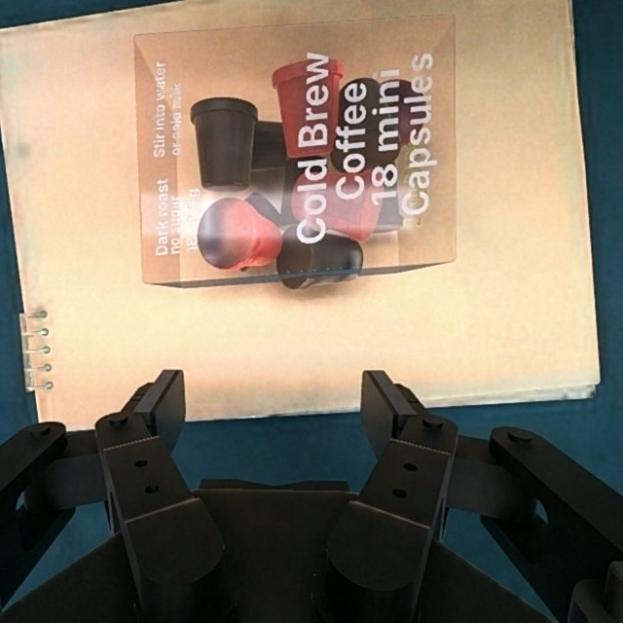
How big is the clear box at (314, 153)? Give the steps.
Real size ≈ 11.2 cm
Edges: (138, 160), (455, 149)
Size in pixels = √((455 − 138)² + (160 − 149)²) = 317 px
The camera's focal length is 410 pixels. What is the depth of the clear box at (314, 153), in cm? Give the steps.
Distance = focal length × real size / size in pixels = 410 × 11.2 / 317 = 14.5 cm
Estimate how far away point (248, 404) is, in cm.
21.6
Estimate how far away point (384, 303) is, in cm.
21.1
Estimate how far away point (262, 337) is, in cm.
21.5
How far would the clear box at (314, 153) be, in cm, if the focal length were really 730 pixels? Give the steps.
Distance = focal length × real size / size in pixels = 730 × 11.2 / 317 = 25.8 cm
